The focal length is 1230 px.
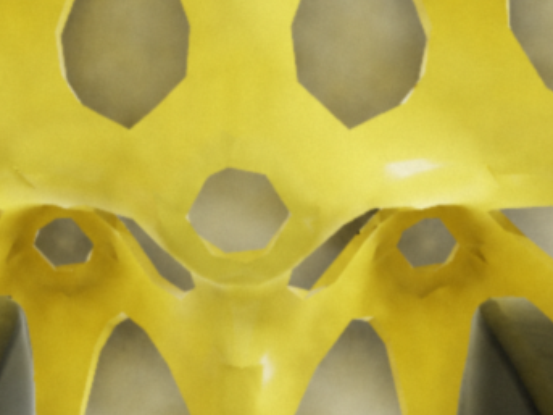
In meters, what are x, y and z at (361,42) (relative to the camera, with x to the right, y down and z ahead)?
(0.011, -0.021, 0.156)

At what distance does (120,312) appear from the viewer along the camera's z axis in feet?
0.509

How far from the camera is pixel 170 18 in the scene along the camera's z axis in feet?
0.505

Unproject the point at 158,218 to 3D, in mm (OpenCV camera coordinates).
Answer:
(-10, 1, 109)

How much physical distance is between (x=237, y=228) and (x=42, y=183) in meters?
0.045

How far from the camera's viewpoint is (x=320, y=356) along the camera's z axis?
0.142 m

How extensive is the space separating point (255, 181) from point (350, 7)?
26mm

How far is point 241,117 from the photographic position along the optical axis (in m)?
0.108

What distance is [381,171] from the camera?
0.119 metres

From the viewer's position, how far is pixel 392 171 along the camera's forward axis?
12.1 centimetres

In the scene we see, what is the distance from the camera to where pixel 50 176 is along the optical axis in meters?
0.123

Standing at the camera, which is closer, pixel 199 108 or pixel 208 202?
pixel 199 108

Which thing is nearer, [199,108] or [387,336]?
[199,108]

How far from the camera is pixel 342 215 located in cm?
11.6

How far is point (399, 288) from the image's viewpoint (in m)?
0.163

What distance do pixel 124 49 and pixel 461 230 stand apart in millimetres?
49

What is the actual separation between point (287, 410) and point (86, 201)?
3.3 cm

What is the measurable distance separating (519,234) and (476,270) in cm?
1.2

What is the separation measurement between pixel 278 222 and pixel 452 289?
2.5 centimetres

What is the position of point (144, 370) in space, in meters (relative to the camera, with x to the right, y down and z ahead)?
(-0.019, 0.023, 0.172)
